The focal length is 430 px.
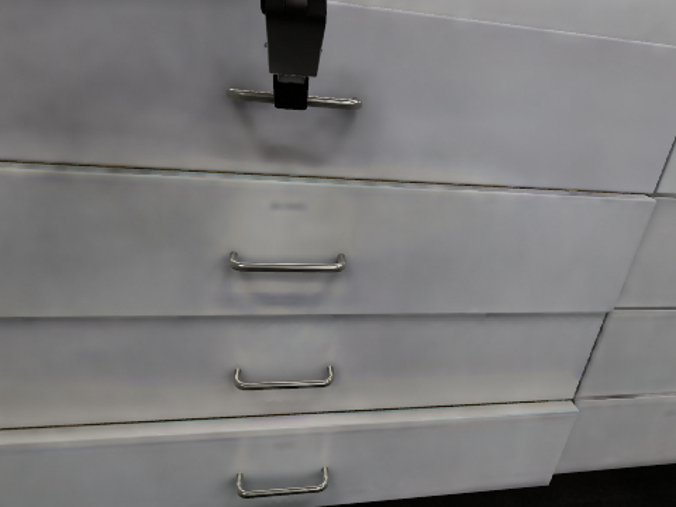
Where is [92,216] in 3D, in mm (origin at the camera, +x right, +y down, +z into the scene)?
(-208, -32, 380)

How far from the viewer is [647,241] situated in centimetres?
47.2

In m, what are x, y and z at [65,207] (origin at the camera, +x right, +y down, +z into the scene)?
(-0.227, -0.038, 0.374)

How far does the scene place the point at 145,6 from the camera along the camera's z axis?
326 millimetres

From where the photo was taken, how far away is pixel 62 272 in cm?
39.8

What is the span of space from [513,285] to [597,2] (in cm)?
27.2

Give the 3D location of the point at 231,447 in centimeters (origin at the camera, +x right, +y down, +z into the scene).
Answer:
(-12.1, 22.1, 50.2)

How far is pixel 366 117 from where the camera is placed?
378mm

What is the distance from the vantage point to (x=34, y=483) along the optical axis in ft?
1.605

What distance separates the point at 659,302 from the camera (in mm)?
513

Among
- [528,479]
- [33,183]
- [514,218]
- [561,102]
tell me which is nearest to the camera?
[33,183]

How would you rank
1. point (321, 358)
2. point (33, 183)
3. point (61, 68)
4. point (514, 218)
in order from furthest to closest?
point (321, 358) → point (514, 218) → point (33, 183) → point (61, 68)

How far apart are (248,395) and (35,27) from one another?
0.383 m

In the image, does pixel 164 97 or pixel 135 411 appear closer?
pixel 164 97

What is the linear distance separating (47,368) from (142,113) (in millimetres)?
278

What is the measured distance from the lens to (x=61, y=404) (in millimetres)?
469

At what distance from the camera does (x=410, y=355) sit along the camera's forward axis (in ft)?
1.635

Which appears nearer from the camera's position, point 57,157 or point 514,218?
point 57,157

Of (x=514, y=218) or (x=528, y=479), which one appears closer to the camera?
(x=514, y=218)

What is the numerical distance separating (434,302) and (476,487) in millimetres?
317

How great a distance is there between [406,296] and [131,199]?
274mm

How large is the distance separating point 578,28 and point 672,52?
0.101 m

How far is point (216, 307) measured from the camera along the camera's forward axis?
43.2cm
